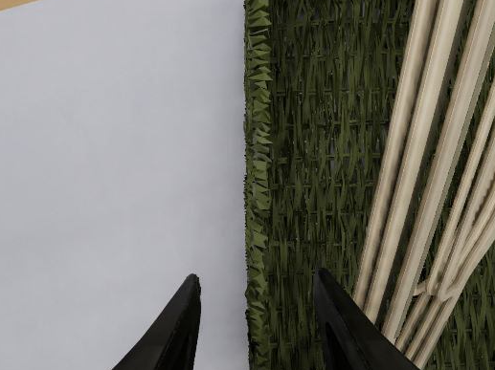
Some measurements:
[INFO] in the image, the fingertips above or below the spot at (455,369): above
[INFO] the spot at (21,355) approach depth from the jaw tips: 0.026 m
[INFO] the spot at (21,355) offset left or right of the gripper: left 0.194 m
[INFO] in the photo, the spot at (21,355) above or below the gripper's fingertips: below
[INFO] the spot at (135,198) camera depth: 0.199 m
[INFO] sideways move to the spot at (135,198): left 0.100 m
